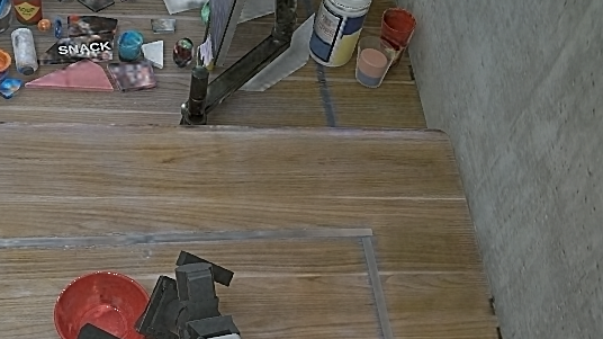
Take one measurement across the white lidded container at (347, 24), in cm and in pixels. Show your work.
Real size ≈ 10.2 cm
Edge pixels: (319, 9), (363, 24)
Size in the image = sqrt((363 - 319)^2 + (24 - 9)^2) = 46 px
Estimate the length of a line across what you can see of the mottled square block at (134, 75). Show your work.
Real size ≈ 8.9 cm
Edge pixels: (112, 78), (153, 74)
Size in the image = sqrt((153 - 112)^2 + (78 - 74)^2) = 41 px
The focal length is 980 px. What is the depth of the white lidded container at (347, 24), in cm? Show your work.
Depth = focal length * real size / size in the image = 980 * 10.2 / 46 = 217.3 cm
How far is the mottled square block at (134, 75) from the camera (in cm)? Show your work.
Depth = focal length * real size / size in the image = 980 * 8.9 / 41 = 212.7 cm
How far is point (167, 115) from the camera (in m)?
2.11
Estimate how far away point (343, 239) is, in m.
1.88
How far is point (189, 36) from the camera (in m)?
2.25
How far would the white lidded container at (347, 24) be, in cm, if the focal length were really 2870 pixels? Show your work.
Depth = focal length * real size / size in the image = 2870 * 10.2 / 46 = 636.4 cm
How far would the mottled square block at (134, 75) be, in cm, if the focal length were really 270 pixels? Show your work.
Depth = focal length * real size / size in the image = 270 * 8.9 / 41 = 58.6 cm
